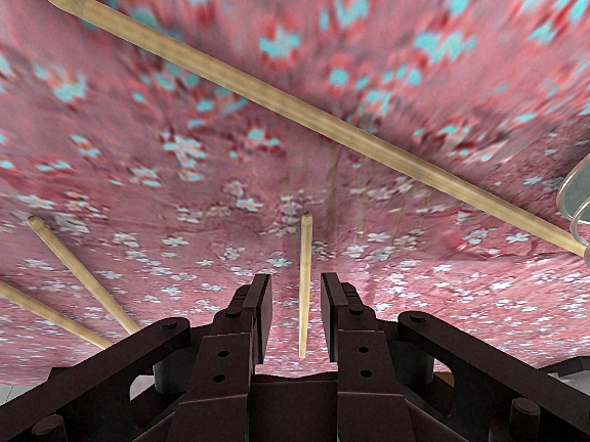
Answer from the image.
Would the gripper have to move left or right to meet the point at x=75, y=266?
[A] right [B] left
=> [B]
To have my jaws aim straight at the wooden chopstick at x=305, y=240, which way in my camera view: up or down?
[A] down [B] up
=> [B]
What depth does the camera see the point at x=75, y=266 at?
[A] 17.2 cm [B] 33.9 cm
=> [A]
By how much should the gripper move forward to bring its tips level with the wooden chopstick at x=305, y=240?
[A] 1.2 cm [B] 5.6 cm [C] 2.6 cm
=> [A]
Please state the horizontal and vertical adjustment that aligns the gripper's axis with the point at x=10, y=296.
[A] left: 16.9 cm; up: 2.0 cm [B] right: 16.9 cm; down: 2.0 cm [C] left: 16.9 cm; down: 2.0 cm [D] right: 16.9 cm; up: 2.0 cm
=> [C]
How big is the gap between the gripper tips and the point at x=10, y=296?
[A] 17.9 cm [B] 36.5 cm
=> [A]
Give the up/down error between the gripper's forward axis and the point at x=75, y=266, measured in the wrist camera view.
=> up: 0.7 cm
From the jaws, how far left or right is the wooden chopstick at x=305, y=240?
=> right: 0.4 cm
